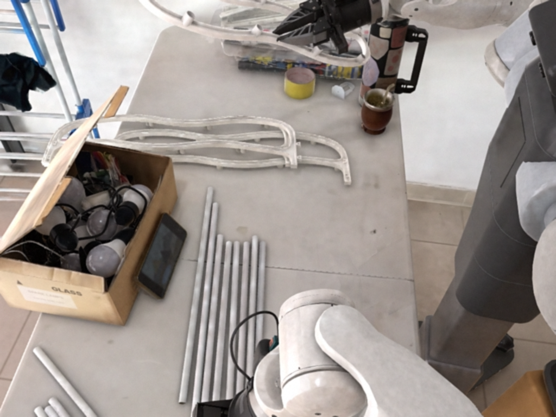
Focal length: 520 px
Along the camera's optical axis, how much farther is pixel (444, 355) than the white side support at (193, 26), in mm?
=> by 246 mm
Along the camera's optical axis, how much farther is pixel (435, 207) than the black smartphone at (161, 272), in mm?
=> by 1104 mm
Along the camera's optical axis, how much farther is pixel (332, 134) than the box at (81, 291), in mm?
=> by 446 mm
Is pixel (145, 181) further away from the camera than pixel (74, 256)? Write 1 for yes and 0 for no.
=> 1
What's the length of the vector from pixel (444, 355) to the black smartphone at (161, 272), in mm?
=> Roughly 578 mm in a straight line.
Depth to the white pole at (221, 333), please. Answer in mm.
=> The camera is 966 mm from the white pole at (221, 333).
